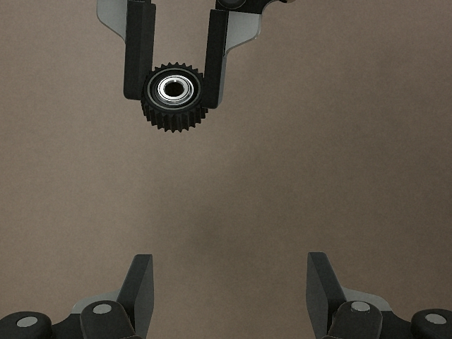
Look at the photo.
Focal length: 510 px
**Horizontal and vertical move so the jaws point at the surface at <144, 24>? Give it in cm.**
Left 3.3 centimetres, up 8.9 centimetres

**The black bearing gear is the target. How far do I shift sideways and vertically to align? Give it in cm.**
Left 2.5 centimetres, up 6.3 centimetres

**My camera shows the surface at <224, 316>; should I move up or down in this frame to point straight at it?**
Down

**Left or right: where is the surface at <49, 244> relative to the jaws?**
Left

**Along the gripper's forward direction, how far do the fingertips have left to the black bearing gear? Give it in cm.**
4.2 centimetres

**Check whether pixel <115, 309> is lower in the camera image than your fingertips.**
Yes

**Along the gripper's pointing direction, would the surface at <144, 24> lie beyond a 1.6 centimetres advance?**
Yes

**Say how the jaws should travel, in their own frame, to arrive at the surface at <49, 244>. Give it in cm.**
Left 9.4 centimetres, down 2.1 centimetres, forward 7.6 centimetres

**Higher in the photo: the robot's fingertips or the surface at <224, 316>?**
The robot's fingertips

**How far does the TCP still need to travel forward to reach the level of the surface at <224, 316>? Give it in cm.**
5.1 centimetres

